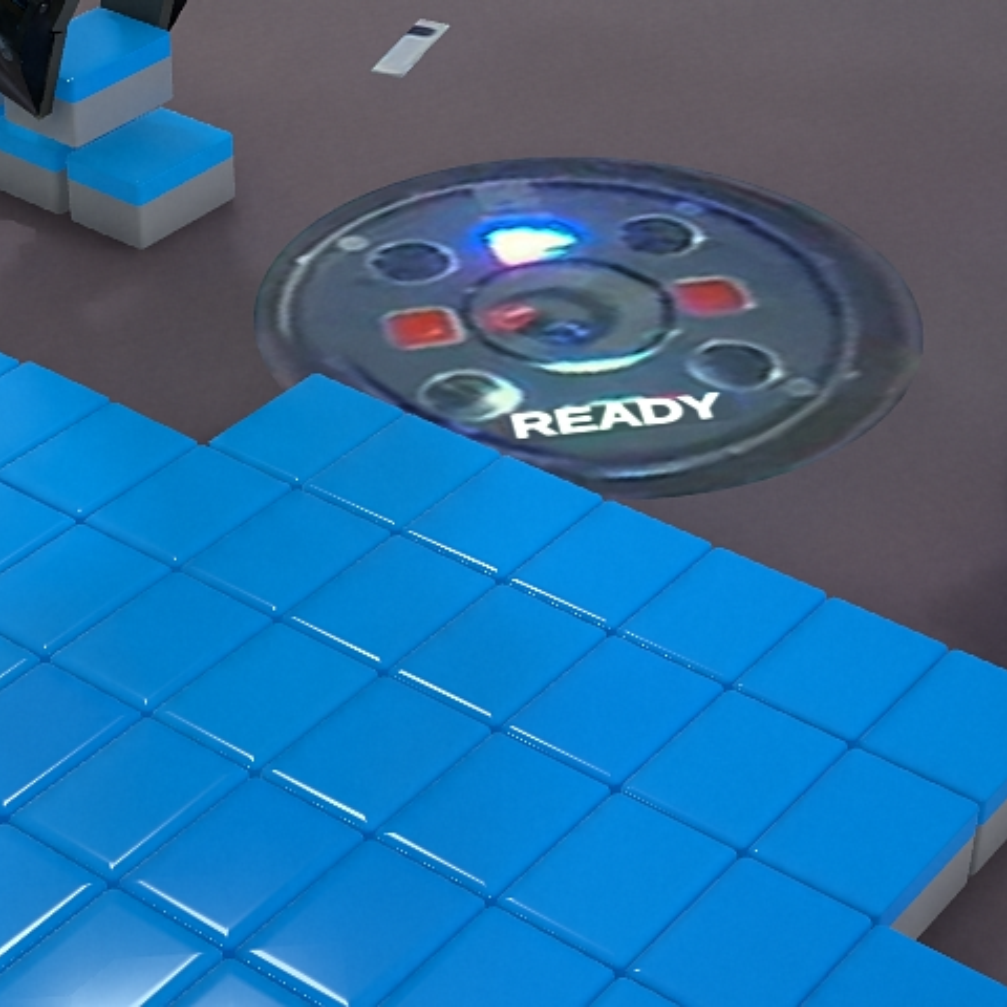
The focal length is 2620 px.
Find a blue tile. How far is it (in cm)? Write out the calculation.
Pixel: (103, 84)
Endpoints: (7, 119), (169, 34)
Apparent size = √((169 − 7)² + (119 − 34)²) = 183 px
Real size ≈ 6.5 cm
Depth = focal length × real size ÷ apparent size = 2620 × 6.5 ÷ 183 = 93.1 cm
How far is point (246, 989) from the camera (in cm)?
59.6
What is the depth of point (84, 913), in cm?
61.7
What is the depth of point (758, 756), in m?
0.659
